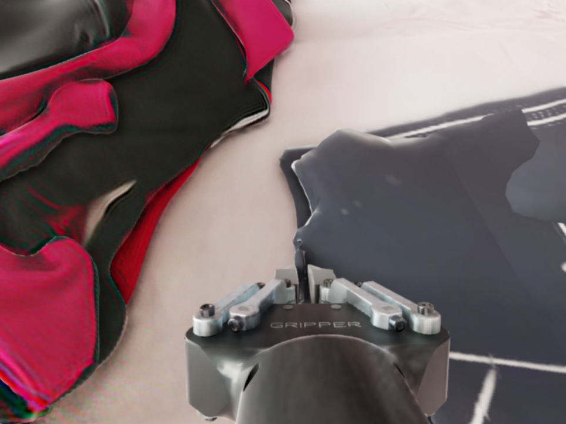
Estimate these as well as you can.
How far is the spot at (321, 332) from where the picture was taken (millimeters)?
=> 117
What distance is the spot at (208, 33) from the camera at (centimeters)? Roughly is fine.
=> 35
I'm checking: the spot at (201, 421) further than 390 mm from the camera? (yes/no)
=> No
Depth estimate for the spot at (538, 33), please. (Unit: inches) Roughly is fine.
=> 17
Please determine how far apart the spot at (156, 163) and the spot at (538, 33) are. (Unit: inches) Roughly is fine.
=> 20
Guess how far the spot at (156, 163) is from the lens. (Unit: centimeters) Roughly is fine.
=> 30
